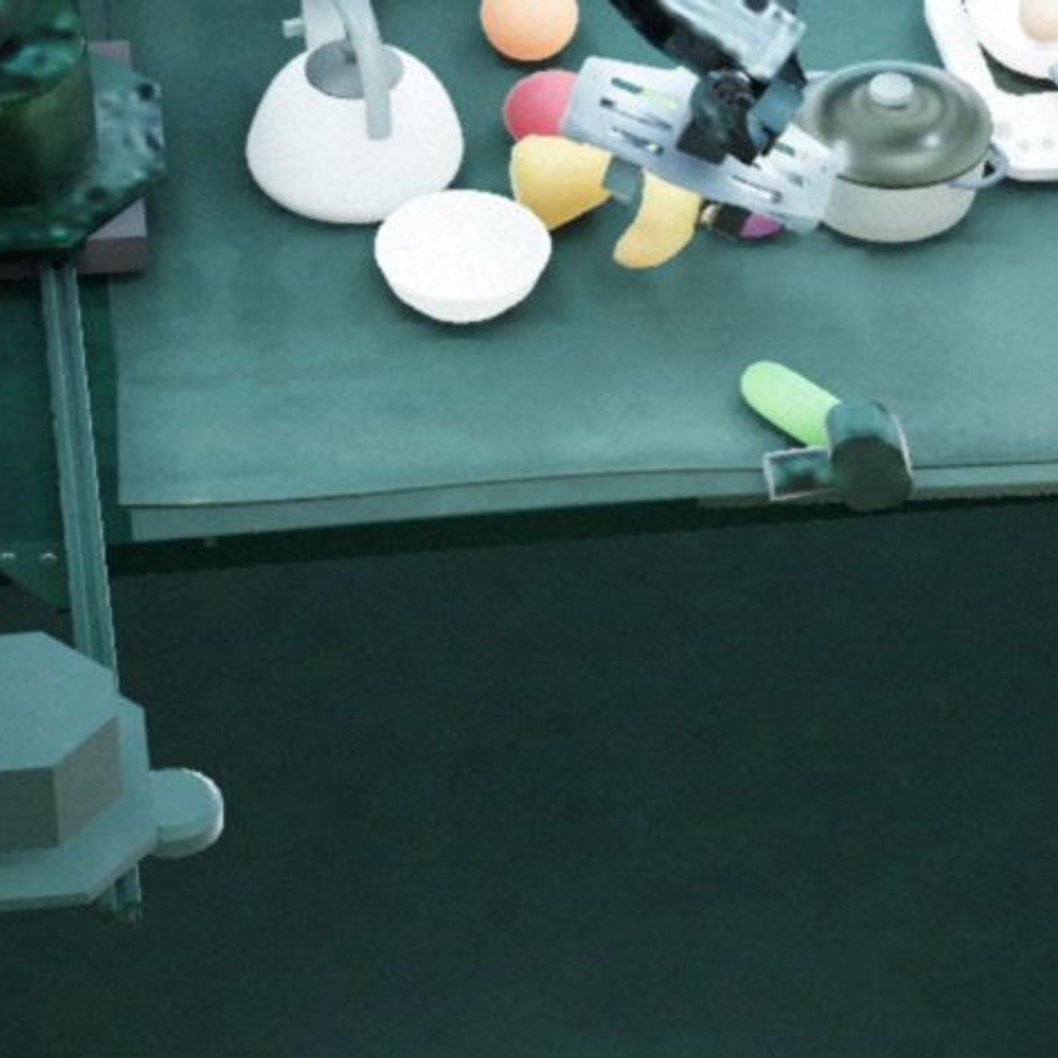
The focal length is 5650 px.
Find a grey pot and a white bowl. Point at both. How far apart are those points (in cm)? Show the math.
Grey pot: at (873, 224), depth ≈ 328.1 cm
White bowl: at (496, 253), depth ≈ 328.1 cm
Offset across the image ≈ 22.0 cm
Depth offset = 328.1 − 328.1 = 0.0 cm
Distance = √(offset across the image² + depth offset²) = √(22.0² + 0.0²) = 22.0 cm
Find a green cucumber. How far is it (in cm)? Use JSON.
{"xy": [782, 405], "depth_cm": 315.9}
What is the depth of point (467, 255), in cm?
328.0
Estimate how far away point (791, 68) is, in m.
3.080
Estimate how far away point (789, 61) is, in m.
3.075
